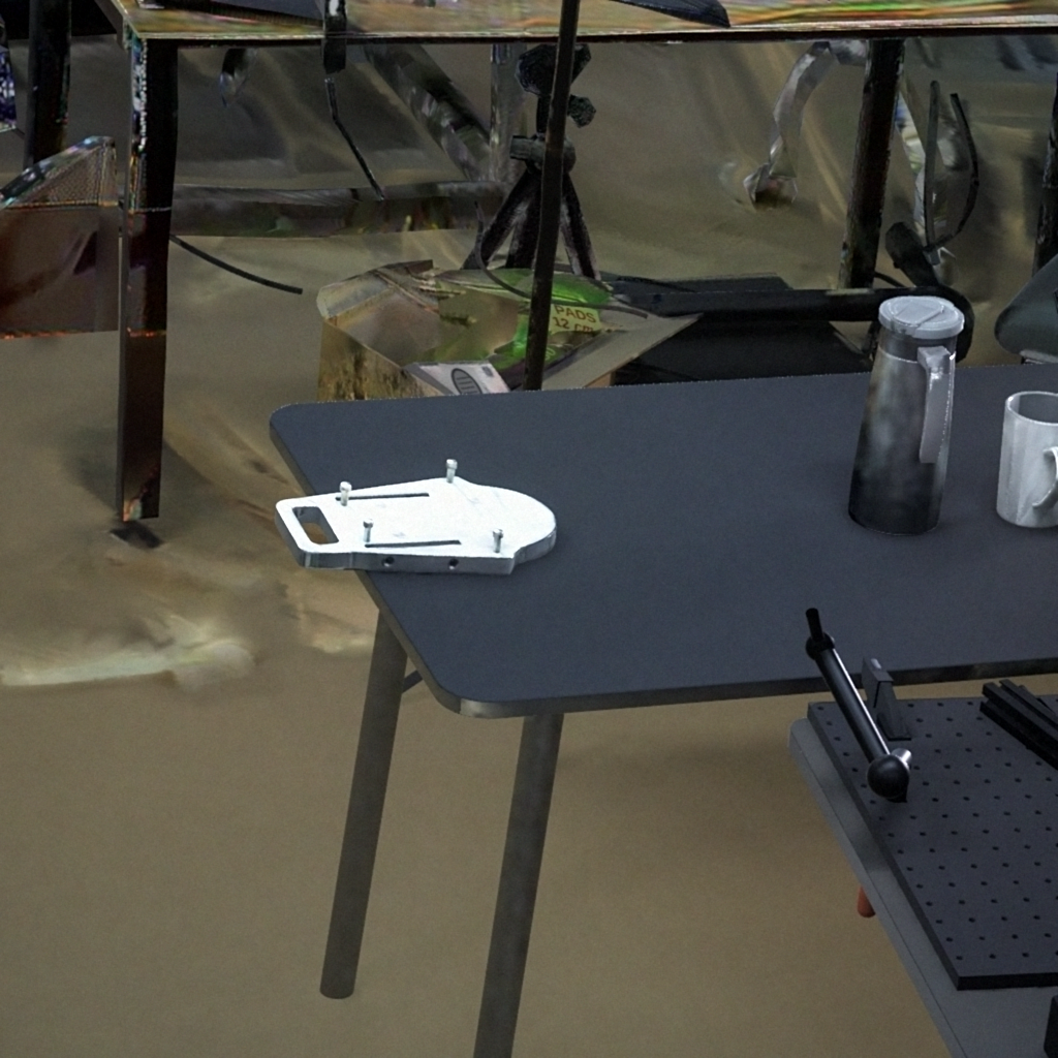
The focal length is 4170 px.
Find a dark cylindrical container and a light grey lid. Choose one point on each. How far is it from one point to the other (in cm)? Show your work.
Dark cylindrical container: at (905, 363), depth ≈ 426.4 cm
Light grey lid: at (907, 317), depth ≈ 425.4 cm
Gap in the image plane ≈ 4.6 cm
Depth gap = 426.4 - 425.4 = 1.0 cm
Total distance = √(gap in the image plane² + depth gap²) = √(4.6² + 1.0²) = 4.7 cm
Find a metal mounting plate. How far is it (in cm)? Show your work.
Position in the image: (375, 528)
Edge pixels: (275, 510), (555, 520)
Size in the image = √((555 - 275)² + (520 - 510)²) = 280 px
Actual size ≈ 28.6 cm
Depth = focal length × actual size / size in the image = 4170 × 28.6 / 280 = 425.9 cm
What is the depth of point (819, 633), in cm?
376.1
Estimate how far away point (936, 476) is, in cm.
432.4
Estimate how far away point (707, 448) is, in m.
4.495
